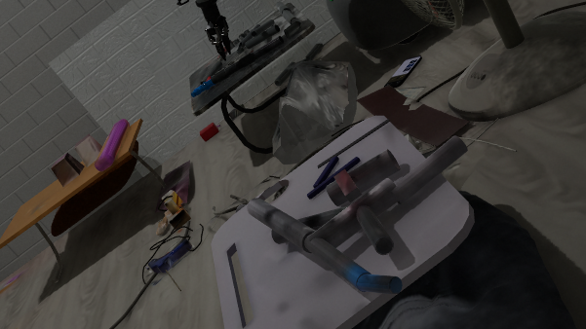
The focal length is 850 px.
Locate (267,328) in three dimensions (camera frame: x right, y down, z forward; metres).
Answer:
(-0.036, 0.234, 1.210)

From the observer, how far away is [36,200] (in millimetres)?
3098

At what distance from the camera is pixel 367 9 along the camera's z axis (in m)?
2.63

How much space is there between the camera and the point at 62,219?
3246 mm

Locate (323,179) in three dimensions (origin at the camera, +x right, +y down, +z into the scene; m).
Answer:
(0.054, 0.027, 1.518)

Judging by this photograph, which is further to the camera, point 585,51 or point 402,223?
point 585,51

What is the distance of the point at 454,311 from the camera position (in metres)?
1.33

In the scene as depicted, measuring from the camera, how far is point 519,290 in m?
1.28

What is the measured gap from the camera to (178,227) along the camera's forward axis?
2.68m

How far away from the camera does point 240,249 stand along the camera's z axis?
1.51 meters

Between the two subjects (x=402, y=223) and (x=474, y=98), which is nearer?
(x=402, y=223)

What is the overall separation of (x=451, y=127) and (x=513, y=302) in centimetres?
81.3

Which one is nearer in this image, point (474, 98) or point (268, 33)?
point (474, 98)

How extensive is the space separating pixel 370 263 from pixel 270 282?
208 mm

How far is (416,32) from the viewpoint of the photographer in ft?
8.84

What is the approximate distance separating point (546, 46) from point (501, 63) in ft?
0.36

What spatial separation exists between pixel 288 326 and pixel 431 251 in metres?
0.23
